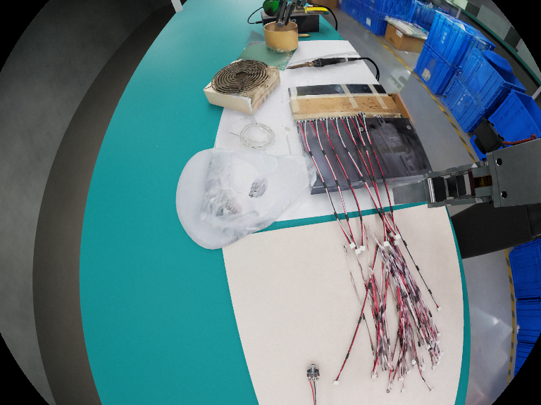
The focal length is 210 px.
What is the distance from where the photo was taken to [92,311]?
0.865 ft

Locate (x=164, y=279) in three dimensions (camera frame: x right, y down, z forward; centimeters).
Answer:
(-16.4, 11.9, 27.6)

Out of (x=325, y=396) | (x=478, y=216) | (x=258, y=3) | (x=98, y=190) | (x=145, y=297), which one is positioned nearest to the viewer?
(x=325, y=396)

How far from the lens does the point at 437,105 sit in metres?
1.264

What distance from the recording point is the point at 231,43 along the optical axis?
0.489 metres

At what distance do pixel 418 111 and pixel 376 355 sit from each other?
175.6 centimetres

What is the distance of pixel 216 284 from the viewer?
267 mm

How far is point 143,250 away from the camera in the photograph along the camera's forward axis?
296mm

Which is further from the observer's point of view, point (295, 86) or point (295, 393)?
point (295, 86)

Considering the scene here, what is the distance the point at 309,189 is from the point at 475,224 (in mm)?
579

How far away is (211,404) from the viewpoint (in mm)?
198

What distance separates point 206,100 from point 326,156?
291 millimetres

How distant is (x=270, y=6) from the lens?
39.3 centimetres

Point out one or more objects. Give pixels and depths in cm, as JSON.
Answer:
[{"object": "potentiometer", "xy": [313, 371], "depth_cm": 19.9}, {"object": "tan cylindrical cup", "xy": [273, 34], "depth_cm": 38.5}, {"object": "jig board", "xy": [334, 100], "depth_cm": 34.2}, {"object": "translucent plastic bag", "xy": [251, 189], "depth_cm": 29.2}, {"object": "beige sheet", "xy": [288, 297], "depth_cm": 24.9}]

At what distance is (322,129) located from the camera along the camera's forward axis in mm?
301

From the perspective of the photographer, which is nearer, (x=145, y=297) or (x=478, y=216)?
(x=145, y=297)

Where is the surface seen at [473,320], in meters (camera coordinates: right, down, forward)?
(1.291, 0.757, 0.698)

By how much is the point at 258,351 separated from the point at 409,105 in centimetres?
184.5
